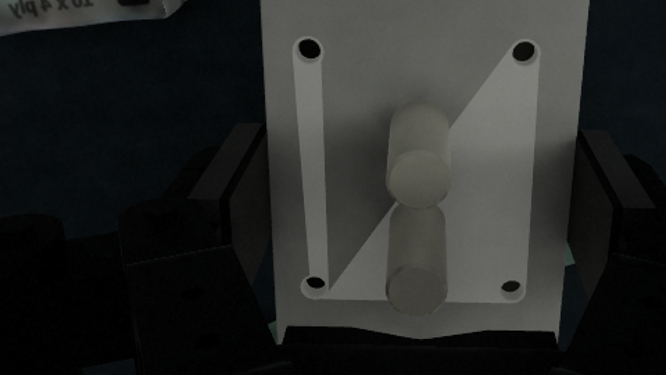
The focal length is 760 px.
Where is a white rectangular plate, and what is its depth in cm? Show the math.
Pixel: (475, 135)
Edges: (266, 127), (576, 127)
Apparent span = 576 - 266 = 310 px
Actual span ≈ 5.9 cm
Distance = focal length · actual span / apparent span = 760 · 5.9 / 310 = 14.5 cm
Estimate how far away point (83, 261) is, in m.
0.106
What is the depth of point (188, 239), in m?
0.103
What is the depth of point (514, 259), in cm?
15.3
